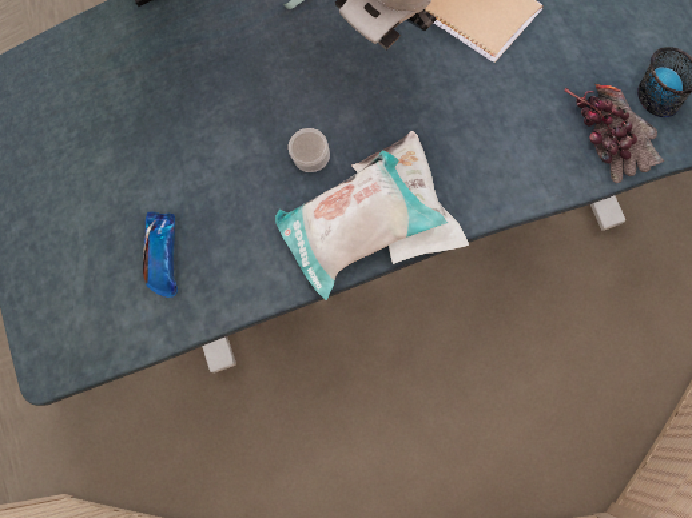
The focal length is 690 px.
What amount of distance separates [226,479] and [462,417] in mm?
643

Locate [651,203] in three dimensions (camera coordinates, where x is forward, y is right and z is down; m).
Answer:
(1.789, 0.847, -0.173)

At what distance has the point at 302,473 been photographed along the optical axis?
5.609 ft

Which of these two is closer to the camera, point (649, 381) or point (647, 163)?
point (647, 163)

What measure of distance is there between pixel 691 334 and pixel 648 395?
0.210 m

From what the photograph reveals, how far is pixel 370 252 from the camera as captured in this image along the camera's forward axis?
3.353 ft

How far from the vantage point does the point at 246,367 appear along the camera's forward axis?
179.2 centimetres

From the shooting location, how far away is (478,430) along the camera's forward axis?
1.692m

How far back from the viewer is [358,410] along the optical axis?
1.735 metres

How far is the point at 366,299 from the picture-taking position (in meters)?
1.804

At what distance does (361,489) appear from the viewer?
5.528ft

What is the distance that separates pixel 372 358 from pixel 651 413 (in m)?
0.759

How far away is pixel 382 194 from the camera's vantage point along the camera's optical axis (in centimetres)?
100.9

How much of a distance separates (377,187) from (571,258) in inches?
37.31

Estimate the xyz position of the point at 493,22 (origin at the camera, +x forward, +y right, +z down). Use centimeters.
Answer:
(112.9, 25.6, -41.4)
